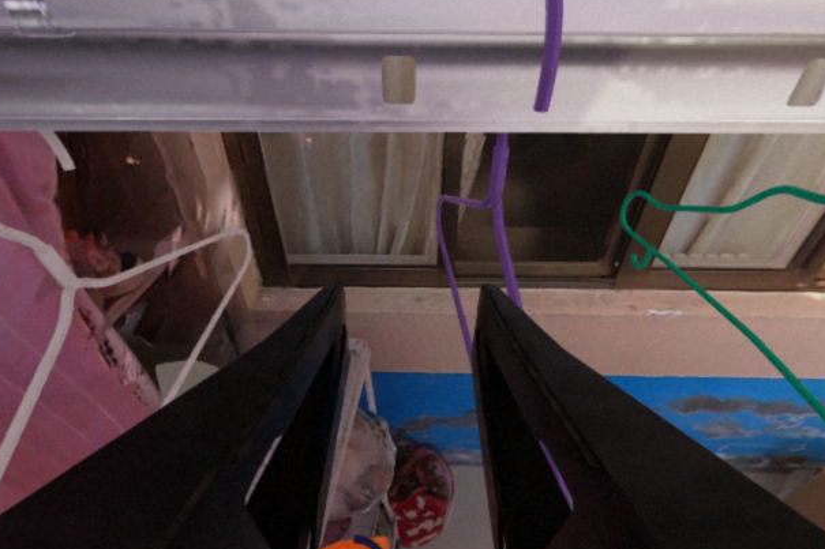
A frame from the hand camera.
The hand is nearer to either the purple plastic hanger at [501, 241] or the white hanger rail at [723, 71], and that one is the purple plastic hanger.
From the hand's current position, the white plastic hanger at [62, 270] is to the left.
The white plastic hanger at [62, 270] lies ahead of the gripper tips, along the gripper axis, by 0.082 m.
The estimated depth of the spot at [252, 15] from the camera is 0.138 m.
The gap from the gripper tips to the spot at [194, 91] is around 0.141 m.
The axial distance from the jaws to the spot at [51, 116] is 0.096 m.
